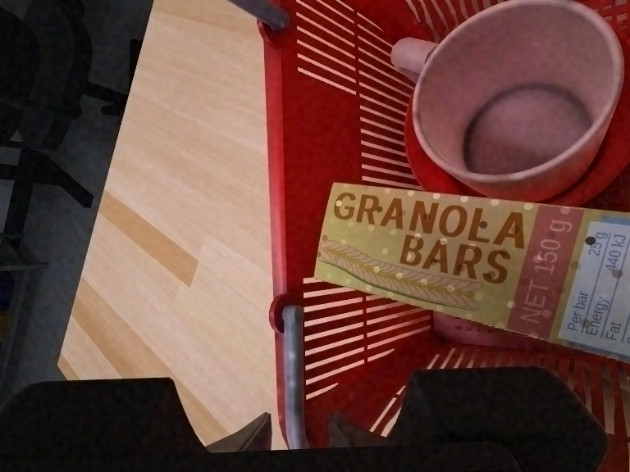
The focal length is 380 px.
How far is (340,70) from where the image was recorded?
0.699ft

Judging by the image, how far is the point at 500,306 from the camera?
10.4cm

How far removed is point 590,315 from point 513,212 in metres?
0.031

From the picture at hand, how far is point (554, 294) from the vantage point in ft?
0.319

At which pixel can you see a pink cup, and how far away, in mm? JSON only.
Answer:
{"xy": [482, 82], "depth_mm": 219}

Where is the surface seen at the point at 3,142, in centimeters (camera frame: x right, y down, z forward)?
(-99.3, -30.0, 120.8)

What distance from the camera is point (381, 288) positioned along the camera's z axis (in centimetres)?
12.3

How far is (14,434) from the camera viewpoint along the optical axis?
0.041 metres

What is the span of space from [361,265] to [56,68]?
1528 mm

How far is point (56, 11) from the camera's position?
4.117 ft

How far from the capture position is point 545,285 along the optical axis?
9.8 centimetres

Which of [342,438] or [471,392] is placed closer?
[471,392]

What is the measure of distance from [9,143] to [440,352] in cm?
172.9

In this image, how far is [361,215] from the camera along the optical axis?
0.127m

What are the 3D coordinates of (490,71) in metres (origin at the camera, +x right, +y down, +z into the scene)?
(0.098, -0.091, 0.211)

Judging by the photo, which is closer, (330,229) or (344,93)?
(330,229)

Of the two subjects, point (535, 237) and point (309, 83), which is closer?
point (535, 237)

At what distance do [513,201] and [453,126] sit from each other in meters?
0.141

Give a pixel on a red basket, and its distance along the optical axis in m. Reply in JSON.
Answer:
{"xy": [301, 156], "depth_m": 0.189}
